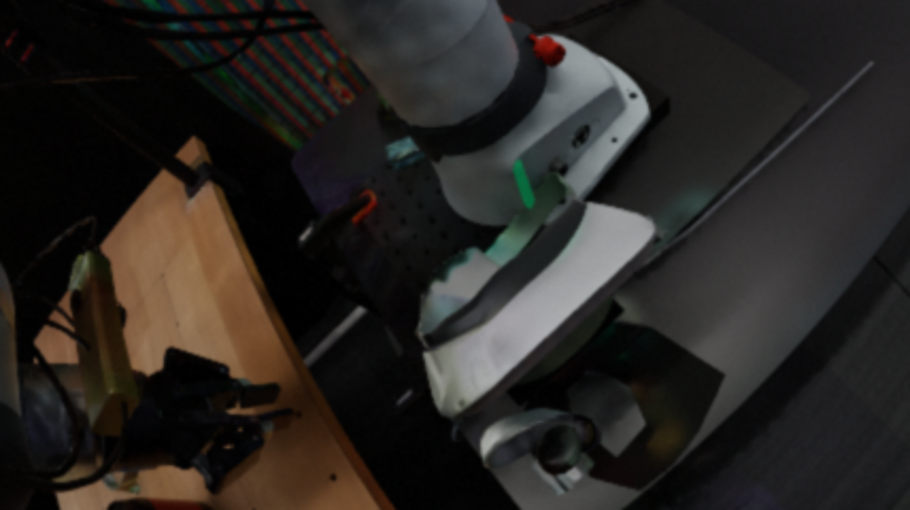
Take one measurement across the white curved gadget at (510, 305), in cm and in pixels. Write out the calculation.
True size ~ 14.6 cm
Opposite edges: (427, 375), (626, 210)
Size in pixels = sqrt((626 - 427)**2 + (375 - 210)**2) = 259 px
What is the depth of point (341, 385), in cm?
144.3
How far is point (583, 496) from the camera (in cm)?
40.2
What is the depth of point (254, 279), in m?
0.593
